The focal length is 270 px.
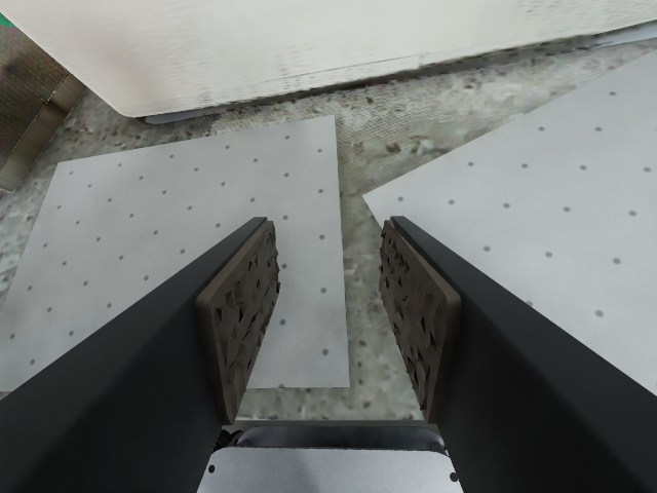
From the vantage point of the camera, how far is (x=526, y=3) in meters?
0.098

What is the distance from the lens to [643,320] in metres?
0.081

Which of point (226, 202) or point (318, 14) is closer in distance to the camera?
point (318, 14)

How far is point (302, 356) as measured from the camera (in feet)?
0.313

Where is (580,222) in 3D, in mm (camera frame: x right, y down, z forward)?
(89, -8, 94)

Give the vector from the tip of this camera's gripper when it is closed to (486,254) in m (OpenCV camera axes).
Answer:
(0.056, -0.001, 0.013)

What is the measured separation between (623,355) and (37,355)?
21.6cm

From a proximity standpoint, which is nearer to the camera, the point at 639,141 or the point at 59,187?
the point at 639,141

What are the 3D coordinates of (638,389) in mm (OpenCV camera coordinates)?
(25, 12, 22)

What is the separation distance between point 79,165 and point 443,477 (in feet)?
1.948

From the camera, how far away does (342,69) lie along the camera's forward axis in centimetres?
12.2

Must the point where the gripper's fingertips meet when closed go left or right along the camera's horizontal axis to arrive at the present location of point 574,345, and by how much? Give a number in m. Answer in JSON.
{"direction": "right", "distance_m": 0.024}

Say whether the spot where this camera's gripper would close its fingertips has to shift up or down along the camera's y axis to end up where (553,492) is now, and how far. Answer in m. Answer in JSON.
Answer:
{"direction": "down", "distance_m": 0.016}

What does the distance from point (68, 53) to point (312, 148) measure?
0.111 meters

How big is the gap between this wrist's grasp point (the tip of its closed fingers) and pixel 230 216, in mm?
62

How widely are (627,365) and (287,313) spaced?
0.106m

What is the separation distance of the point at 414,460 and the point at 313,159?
52.5cm

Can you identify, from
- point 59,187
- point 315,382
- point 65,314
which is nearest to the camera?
point 315,382

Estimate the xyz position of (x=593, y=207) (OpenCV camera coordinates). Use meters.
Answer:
(0.094, -0.014, 0.095)

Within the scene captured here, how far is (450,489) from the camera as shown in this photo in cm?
41.9

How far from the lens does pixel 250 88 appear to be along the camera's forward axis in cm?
13.1

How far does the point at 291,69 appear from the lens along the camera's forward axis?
122 mm

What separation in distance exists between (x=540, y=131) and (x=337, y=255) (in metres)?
0.097

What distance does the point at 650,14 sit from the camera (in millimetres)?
105

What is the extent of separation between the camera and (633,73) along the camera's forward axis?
11.0 centimetres

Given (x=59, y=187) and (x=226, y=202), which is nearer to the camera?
(x=226, y=202)

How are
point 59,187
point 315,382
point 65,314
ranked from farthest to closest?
point 59,187, point 65,314, point 315,382
